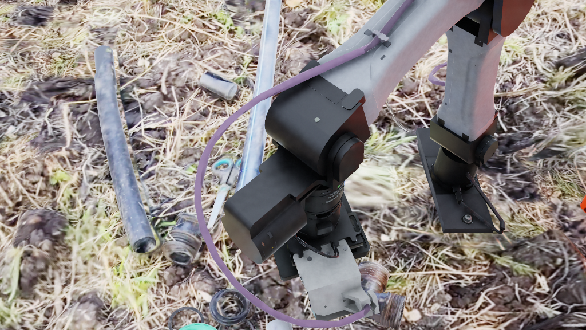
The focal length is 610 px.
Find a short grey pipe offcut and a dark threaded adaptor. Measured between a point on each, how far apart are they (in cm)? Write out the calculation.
Short grey pipe offcut: at (222, 88), depth ≈ 109.0 cm
Dark threaded adaptor: at (189, 244), depth ≈ 82.9 cm
Gap in the image plane ≈ 24.4 cm
Depth gap = 109.0 - 82.9 = 26.1 cm
Distance = √(gap in the image plane² + depth gap²) = √(24.4² + 26.1²) = 35.7 cm
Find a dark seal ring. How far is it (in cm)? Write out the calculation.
Position in the image: (226, 291)
Edge pixels: (215, 294), (242, 320)
Span in pixels = √((242 - 215)² + (320 - 294)²) = 37 px
Physical span ≈ 5.2 cm
Depth = focal length · physical span / span in pixels = 610 · 5.2 / 37 = 85.7 cm
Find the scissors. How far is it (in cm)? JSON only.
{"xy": [225, 176], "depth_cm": 94.9}
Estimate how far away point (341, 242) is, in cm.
65.7
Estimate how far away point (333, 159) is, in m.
0.515
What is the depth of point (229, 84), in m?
1.090
